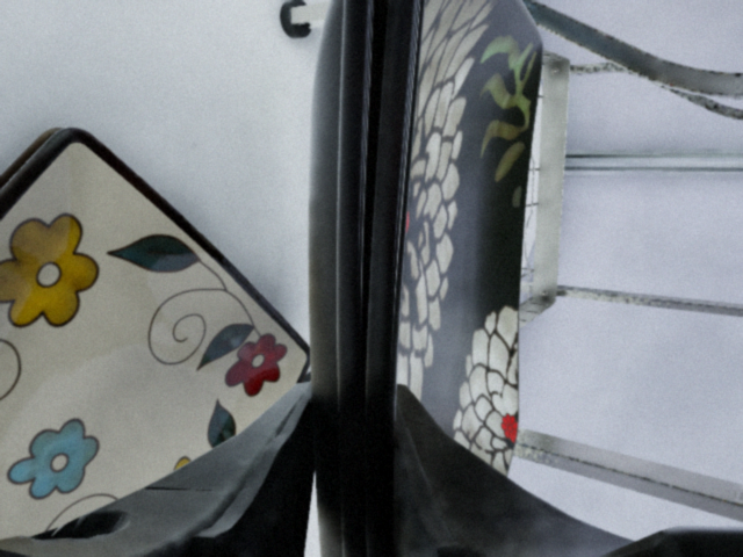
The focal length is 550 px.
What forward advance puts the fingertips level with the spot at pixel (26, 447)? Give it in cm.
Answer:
4.7 centimetres.
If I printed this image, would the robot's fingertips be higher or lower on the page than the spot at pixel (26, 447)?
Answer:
Higher.
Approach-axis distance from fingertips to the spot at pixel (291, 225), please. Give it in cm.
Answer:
23.2 centimetres.
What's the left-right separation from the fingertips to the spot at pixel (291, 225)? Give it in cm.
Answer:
Left 5.1 centimetres.
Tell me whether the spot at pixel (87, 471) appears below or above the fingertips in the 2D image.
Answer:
Below.
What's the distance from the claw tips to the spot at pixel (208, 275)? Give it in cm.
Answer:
19.5 centimetres.
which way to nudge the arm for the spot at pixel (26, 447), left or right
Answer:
Left.
